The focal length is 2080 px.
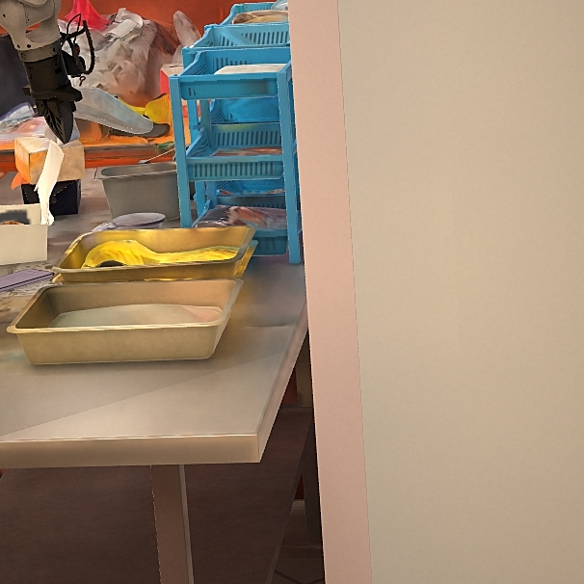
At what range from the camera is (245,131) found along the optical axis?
3.76 m

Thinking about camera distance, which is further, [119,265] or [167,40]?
[167,40]

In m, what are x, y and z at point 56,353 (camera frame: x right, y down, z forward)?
(-0.341, 0.089, 3.013)

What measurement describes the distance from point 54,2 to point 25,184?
50.4 centimetres

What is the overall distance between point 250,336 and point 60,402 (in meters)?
0.37

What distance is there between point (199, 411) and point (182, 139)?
0.83 meters

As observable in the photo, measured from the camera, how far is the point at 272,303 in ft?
10.77

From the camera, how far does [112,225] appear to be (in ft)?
12.41

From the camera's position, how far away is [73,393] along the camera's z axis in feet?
9.46

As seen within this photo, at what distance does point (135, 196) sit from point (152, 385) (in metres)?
1.04

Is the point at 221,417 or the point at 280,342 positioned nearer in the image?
the point at 221,417

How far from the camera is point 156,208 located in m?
3.89

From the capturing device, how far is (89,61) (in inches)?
194.00

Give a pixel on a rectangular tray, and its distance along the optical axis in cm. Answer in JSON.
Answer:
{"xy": [242, 233], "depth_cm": 348.7}

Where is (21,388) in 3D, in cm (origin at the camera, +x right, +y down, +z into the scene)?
(-37.9, 13.6, 292.1)

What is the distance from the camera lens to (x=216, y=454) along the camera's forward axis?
2.67 m

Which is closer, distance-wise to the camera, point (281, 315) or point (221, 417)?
point (221, 417)

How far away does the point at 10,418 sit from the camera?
2.79 metres
